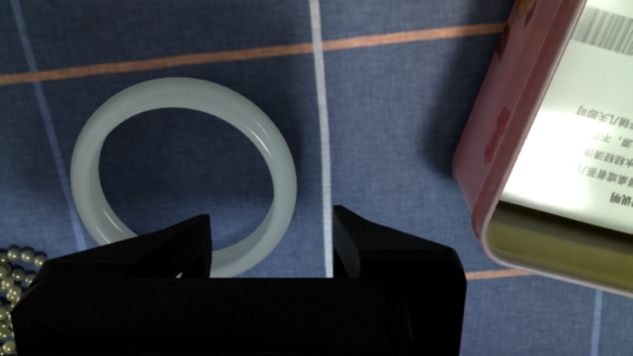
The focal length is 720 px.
### Is the gripper pointing at the pale jade bangle seen at column 238, row 114 tightly enough, meaning within 0.013 m? Reply YES or NO.
NO.

### Say whether I should move up or down, in my camera's view, to point at point column 597, row 28.
For pointing at point column 597, row 28, the required shift in the wrist image is up.

### Does the end effector need a leftward or rightward shift to align with point column 597, row 28?
To bring the tool in line with point column 597, row 28, nudge it right.

### which way to nudge the arm for point column 571, row 184, left or right
To center on point column 571, row 184, the arm must translate right.

### how far up or down should you move the gripper, in its own frame, to line up on point column 568, row 69 in m?
The TCP, moving up or down in the tool frame to center on point column 568, row 69, needs to go 0.038 m up.

### In the left-right direction, how far is point column 568, row 69 from the fingers in m?
Measured left/right from the fingertips, point column 568, row 69 sits 0.094 m right.

### What's the remaining forward stroke to the pale jade bangle seen at column 238, row 114 in m?
The axial distance from the jaws to the pale jade bangle seen at column 238, row 114 is 0.025 m.

